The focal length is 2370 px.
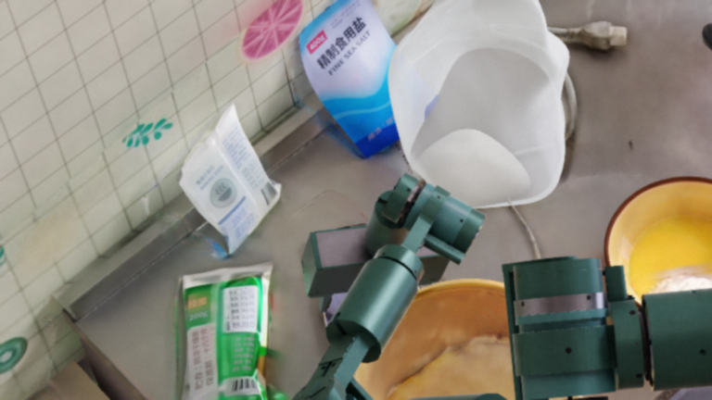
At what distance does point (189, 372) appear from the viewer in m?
2.676

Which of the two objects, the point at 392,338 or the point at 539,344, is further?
the point at 392,338

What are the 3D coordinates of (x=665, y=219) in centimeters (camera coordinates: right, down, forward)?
(35.2, 2.3, 270.4)

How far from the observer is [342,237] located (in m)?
2.540

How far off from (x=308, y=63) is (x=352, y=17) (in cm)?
8.3

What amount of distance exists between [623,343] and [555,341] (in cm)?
5.6

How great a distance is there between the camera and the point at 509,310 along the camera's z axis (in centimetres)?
202.1

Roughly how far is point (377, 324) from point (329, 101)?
0.545 metres

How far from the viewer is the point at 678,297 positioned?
1.965 metres

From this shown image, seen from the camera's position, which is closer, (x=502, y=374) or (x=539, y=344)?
(x=539, y=344)

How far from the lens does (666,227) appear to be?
2700 millimetres

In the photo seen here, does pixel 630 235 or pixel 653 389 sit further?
pixel 630 235

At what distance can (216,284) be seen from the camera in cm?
272.9

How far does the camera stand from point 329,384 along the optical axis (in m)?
2.240

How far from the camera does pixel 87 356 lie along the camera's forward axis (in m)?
2.849

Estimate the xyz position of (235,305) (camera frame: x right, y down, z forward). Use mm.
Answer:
(-138, 120, 2703)

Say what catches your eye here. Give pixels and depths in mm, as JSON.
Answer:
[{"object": "off-white cord", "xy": [603, 36], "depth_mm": 2861}, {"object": "green noodle packet", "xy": [237, 338], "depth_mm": 2677}]

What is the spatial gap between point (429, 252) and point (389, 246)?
195 mm
